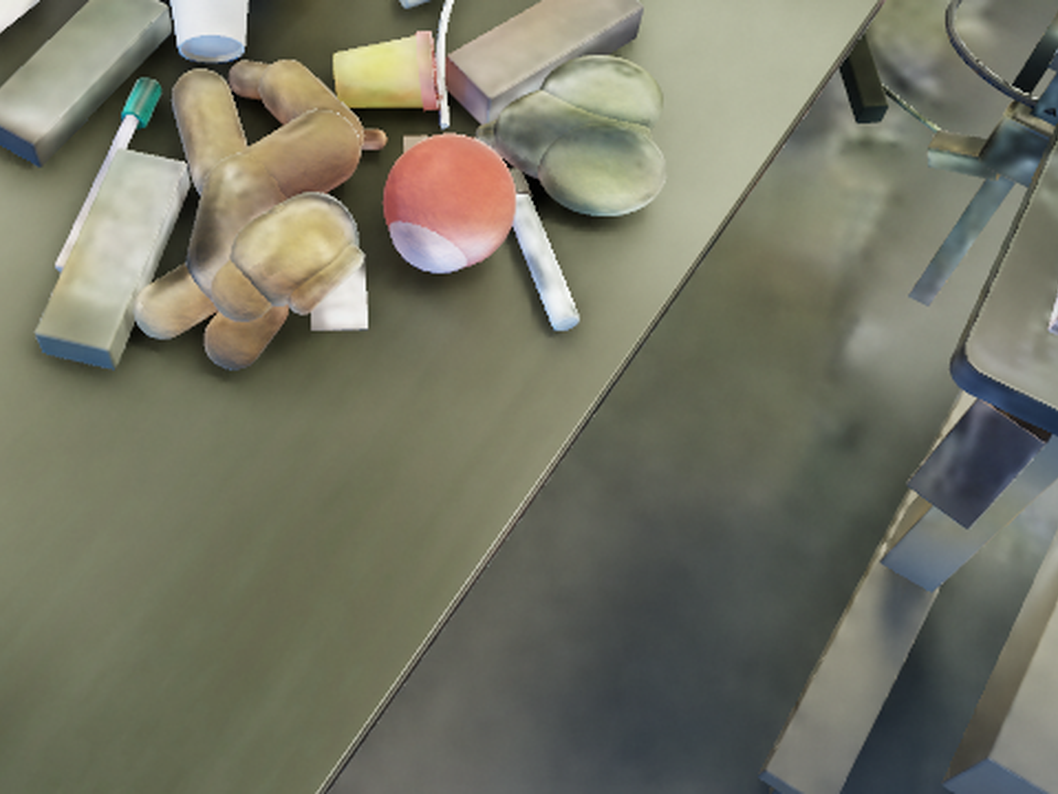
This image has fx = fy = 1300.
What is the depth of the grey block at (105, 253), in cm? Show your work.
True size ≈ 4.6 cm
Endpoints: (75, 241), (154, 273)
Size in pixels = √((154 - 75)² + (273 - 241)²) = 85 px
Distance from the camera = focal length × true size / size in pixels = 1300 × 4.6 / 85 = 70.4 cm
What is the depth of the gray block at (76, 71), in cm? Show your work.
True size ≈ 4.9 cm
Endpoints: (47, 42), (105, 100)
Size in pixels = √((105 - 47)² + (100 - 42)²) = 82 px
Distance from the camera = focal length × true size / size in pixels = 1300 × 4.9 / 82 = 77.7 cm
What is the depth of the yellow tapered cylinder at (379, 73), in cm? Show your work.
True size ≈ 6.1 cm
Endpoints: (335, 77), (436, 69)
Size in pixels = √((436 - 335)² + (77 - 69)²) = 101 px
Distance from the camera = focal length × true size / size in pixels = 1300 × 6.1 / 101 = 78.5 cm
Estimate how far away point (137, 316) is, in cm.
70.1
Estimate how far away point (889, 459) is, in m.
1.51
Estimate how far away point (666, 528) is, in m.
1.46
